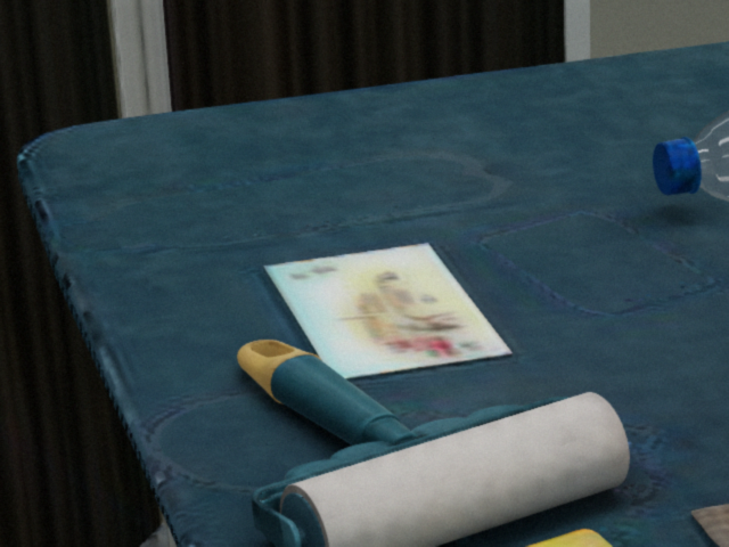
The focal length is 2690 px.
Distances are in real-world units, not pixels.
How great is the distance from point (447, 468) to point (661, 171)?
0.38 m

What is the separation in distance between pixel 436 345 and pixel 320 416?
11.7 cm

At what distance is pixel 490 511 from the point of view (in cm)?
119.4

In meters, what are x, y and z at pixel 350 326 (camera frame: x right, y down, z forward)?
(-0.007, 0.028, 1.408)

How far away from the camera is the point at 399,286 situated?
145.0cm

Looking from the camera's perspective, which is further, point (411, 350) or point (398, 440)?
point (411, 350)

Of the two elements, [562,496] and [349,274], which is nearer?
[562,496]

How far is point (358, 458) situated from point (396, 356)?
0.514ft

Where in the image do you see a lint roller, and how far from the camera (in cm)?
(467, 492), 118.5 cm

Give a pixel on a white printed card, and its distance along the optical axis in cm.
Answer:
(359, 329), 140.4 cm

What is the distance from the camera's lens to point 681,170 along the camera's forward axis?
1.50 metres

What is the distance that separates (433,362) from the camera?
53.79 inches

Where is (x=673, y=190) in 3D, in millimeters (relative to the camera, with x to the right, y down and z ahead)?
(173, -46, 1506)

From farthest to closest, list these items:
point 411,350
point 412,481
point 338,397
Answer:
1. point 411,350
2. point 338,397
3. point 412,481

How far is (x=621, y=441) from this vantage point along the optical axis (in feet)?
4.01

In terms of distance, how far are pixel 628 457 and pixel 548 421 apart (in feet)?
0.14

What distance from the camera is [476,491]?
1187mm

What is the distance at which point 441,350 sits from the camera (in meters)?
1.38

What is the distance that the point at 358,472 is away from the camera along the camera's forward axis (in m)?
1.18
